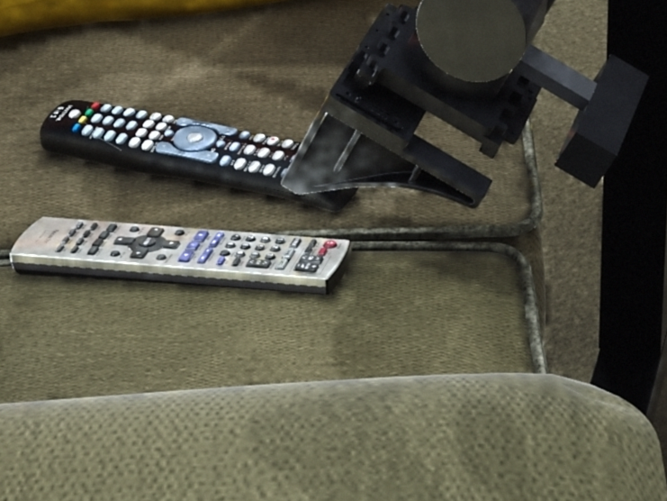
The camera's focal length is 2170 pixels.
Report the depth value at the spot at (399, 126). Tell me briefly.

I'd say 1.16 m.

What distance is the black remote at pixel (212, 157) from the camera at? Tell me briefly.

Approximately 1.30 m.

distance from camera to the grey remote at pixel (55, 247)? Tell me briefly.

It's about 1.24 m away.

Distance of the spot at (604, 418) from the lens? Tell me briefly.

About 0.65 m.

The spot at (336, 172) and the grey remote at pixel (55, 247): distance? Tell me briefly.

Around 0.17 m, point to point.

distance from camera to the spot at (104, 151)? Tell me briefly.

It's about 1.32 m away.

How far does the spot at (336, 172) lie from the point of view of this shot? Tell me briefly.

1.20 m from the camera.

